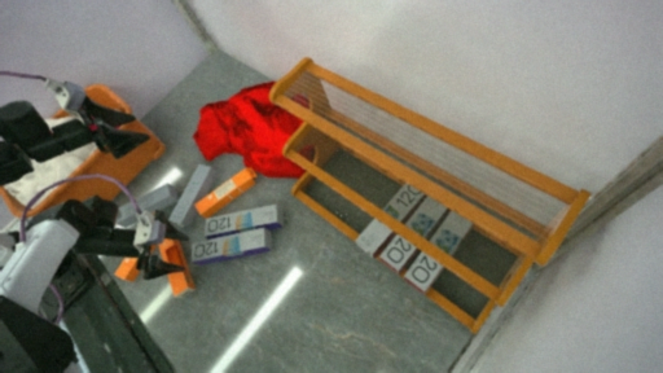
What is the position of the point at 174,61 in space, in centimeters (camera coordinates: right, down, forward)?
(-52.9, -42.0, 114.1)

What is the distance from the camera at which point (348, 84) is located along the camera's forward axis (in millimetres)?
579

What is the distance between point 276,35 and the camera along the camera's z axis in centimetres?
80.7

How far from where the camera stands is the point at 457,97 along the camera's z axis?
0.529 meters

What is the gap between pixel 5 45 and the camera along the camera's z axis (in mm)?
832

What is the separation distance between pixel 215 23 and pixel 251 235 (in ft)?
2.236

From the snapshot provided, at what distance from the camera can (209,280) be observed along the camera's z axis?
2.660ft

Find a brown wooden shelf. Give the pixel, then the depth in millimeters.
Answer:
(420, 170), 482 millimeters

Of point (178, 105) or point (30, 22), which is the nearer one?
point (30, 22)

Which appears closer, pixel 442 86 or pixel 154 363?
pixel 442 86

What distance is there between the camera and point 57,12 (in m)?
0.864

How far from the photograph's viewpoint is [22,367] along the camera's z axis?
43.5cm

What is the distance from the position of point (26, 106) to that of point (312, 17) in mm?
561

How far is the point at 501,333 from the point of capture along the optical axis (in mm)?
657

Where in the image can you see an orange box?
(207, 205)

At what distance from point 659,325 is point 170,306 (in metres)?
0.861

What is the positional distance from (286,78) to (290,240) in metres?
0.378

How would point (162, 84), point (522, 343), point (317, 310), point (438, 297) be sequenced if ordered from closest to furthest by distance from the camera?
point (522, 343) → point (438, 297) → point (317, 310) → point (162, 84)

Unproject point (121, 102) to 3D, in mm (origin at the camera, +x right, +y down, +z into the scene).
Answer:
(-576, -228, 928)
